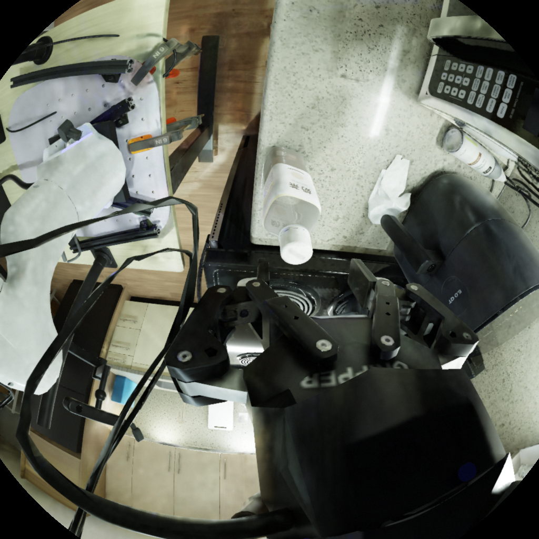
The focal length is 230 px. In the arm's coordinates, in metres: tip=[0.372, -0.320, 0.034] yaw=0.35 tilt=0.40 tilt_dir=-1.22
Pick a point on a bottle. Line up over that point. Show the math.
Bottle: at (282, 182)
Where the gripper would land: (298, 214)
Offset right in the image ≈ -0.014 m
Offset up in the image ≈ 0.014 m
Image right, in the arm's axes = (cos(yaw), sin(yaw)) = (cos(0.35), sin(0.35)) = (0.939, 0.343)
Image up, in the arm's axes = (-sin(yaw), cos(yaw)) = (-0.343, 0.939)
Move = offset right × image right + offset up × image up = -0.014 × (0.939, 0.343) + 0.014 × (-0.343, 0.939) = (-0.018, 0.008) m
Goal = tip + move = (0.372, -0.320) + (-0.018, 0.008) = (0.354, -0.312) m
Distance to move = √((-0.018)² + 0.008²) = 0.01970 m
Lined up before moving (within 0.02 m)? 0.01970 < 0.02, so yes
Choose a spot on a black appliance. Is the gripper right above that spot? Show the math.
Black appliance: at (443, 217)
Where the gripper would land: (298, 214)
Offset right in the image ≈ 0.272 m
Offset up in the image ≈ -0.037 m
Image right, in the arm's axes = (cos(yaw), sin(yaw)) = (cos(0.35), sin(0.35)) = (0.939, 0.343)
Image up, in the arm's axes = (-sin(yaw), cos(yaw)) = (-0.343, 0.939)
Move = offset right × image right + offset up × image up = 0.272 × (0.939, 0.343) + (-0.037) × (-0.343, 0.939) = (0.268, 0.059) m
Goal = tip + move = (0.372, -0.320) + (0.268, 0.059) = (0.640, -0.261) m
Distance to move = √(0.268² + 0.059²) = 0.274 m
Lined up (within 0.02 m)? 0.274 ≥ 0.02, so no
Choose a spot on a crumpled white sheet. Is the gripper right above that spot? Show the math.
Crumpled white sheet: at (398, 171)
Where the gripper would land: (298, 214)
Offset right in the image ≈ 0.206 m
Offset up in the image ≈ -0.008 m, ignoring height (the point only appears above the landing spot because of the viewpoint)
Image right, in the arm's axes = (cos(yaw), sin(yaw)) = (cos(0.35), sin(0.35)) = (0.939, 0.343)
Image up, in the arm's axes = (-sin(yaw), cos(yaw)) = (-0.343, 0.939)
Move = offset right × image right + offset up × image up = 0.206 × (0.939, 0.343) + (-0.008) × (-0.343, 0.939) = (0.196, 0.063) m
Goal = tip + move = (0.372, -0.320) + (0.196, 0.063) = (0.568, -0.257) m
Distance to move = √(0.196² + 0.063²) = 0.206 m
Lined up (within 0.02 m)? 0.206 ≥ 0.02, so no
